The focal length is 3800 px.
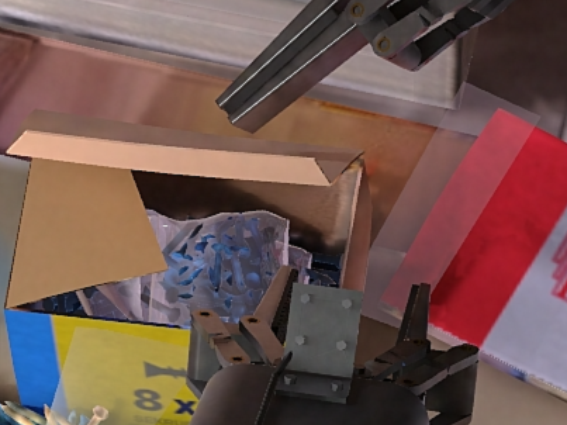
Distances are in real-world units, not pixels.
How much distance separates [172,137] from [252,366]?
18.2cm

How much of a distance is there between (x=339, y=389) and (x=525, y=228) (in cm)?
30.8

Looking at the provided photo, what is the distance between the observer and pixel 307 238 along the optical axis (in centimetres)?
171.5

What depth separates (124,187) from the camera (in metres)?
1.631

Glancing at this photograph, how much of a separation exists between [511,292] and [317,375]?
0.278 metres

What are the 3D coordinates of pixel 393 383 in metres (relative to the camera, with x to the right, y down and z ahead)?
(0.042, 0.066, 1.459)

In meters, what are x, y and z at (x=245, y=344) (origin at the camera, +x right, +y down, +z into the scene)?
(-0.015, 0.052, 1.513)

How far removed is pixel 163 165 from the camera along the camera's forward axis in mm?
1533

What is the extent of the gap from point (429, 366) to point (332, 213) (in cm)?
21.7

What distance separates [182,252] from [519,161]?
181mm

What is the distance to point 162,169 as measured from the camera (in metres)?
1.536

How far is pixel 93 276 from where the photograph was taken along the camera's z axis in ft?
5.272

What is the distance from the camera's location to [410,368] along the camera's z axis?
1507 millimetres

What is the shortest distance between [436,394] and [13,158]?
32.3 cm

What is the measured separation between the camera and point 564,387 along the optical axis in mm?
1688

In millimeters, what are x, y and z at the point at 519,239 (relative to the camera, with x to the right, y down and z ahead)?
(107, 12, 1725)

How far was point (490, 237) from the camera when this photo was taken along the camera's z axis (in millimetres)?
1725

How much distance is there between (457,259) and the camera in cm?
172.0
